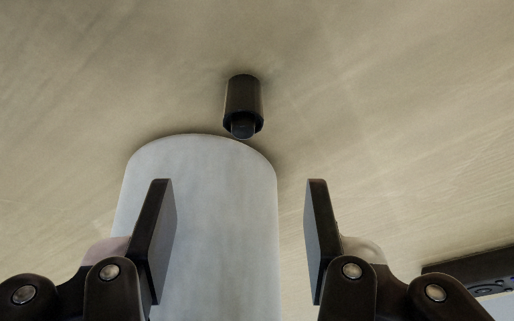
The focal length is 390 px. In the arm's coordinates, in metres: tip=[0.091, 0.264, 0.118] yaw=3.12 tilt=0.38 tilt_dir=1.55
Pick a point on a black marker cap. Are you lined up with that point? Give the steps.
Black marker cap: at (237, 101)
Going straight down, the gripper lands at: (242, 129)
Error right in the picture ≈ -0.002 m
Error up in the picture ≈ 0.006 m
Picture right, in the arm's axes = (cos(yaw), sin(yaw)) = (cos(3.12), sin(3.12)) = (-1.000, 0.022)
Picture up, in the arm's axes = (-sin(yaw), cos(yaw)) = (-0.022, -1.000)
Move = error right × picture right + error up × picture up = -0.002 × (-1.000, 0.022) + 0.006 × (-0.022, -1.000) = (0.002, -0.006) m
Goal = tip + move = (0.091, 0.264) + (0.002, -0.006) = (0.093, 0.258) m
Length of the move = √(0.002² + (-0.006)²) = 0.006 m
Lined up (within 0.02 m)? 0.006 < 0.02, so yes
